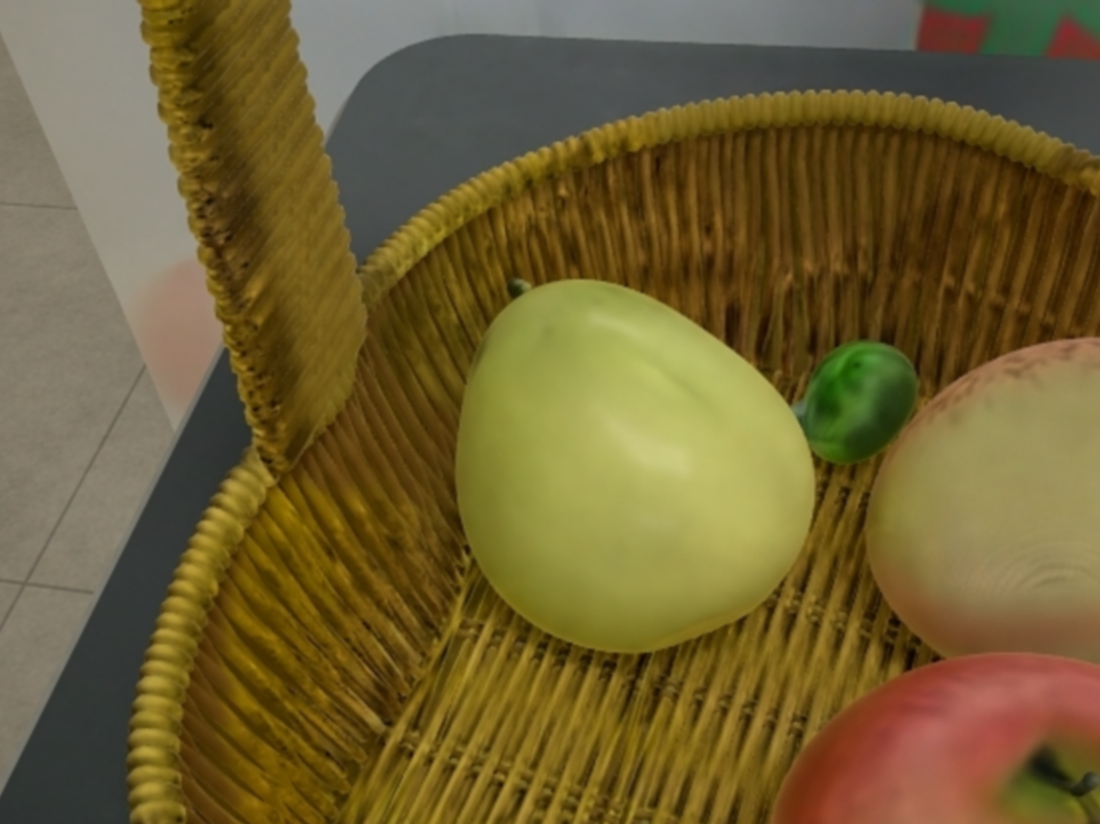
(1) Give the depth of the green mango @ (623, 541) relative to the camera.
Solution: 25.5 cm
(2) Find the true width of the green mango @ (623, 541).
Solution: 8.1 cm
